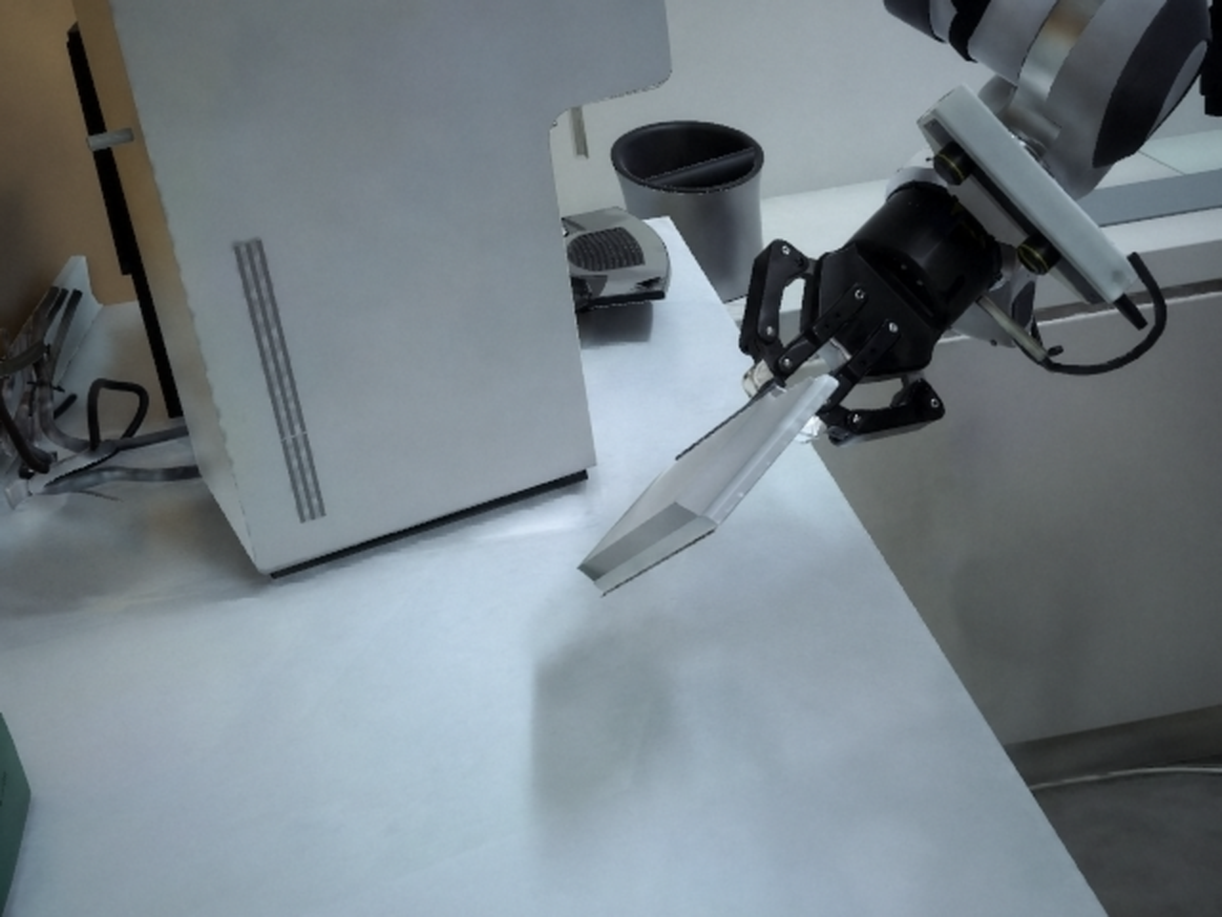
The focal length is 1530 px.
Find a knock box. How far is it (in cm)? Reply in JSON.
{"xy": [705, 161], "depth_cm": 177.9}
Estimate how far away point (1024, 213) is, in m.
0.759
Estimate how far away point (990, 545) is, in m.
1.819
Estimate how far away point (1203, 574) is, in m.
1.874
